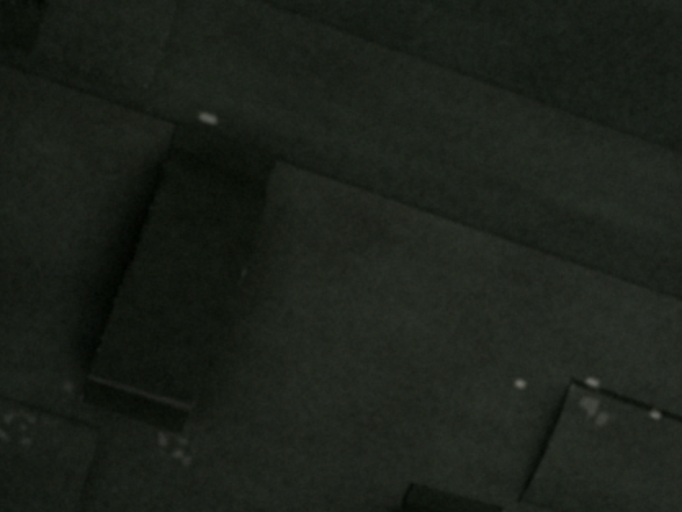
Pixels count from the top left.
Prompt: Please report the distance between the lens and the point at [97, 87].
Response: I'd say 168mm.

Prompt: The point at [584, 308] — depth?
Response: Its depth is about 187mm.

Prompt: How far back from the lens is the point at [380, 476]?
Response: It's about 187mm away.

Prompt: Range to the point at [72, 241]?
Response: The camera is 172mm from the point at [72, 241].

